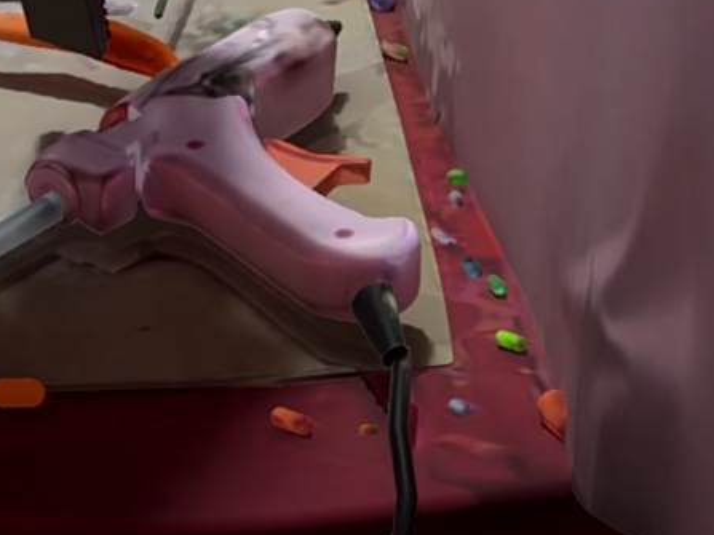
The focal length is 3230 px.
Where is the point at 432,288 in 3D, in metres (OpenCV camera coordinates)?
(0.019, 0.005, 0.820)

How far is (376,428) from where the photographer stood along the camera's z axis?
2.501 ft

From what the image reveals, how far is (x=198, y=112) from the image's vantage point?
83.6 cm

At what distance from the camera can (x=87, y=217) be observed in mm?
819

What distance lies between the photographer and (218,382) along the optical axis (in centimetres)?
77.8

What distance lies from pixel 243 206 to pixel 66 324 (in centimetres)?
5.3

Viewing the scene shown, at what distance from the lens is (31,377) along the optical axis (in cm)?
77.4

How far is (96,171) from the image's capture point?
0.813 metres

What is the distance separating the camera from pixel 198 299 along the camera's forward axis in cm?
80.6

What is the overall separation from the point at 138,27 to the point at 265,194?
15.2cm

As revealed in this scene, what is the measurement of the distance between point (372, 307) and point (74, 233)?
0.318ft

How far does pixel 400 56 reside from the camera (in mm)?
932

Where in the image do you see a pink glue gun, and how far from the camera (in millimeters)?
[249, 194], 802 millimeters

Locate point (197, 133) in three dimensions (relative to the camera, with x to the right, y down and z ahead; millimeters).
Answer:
(-41, -34, 826)

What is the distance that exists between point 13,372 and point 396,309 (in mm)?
94
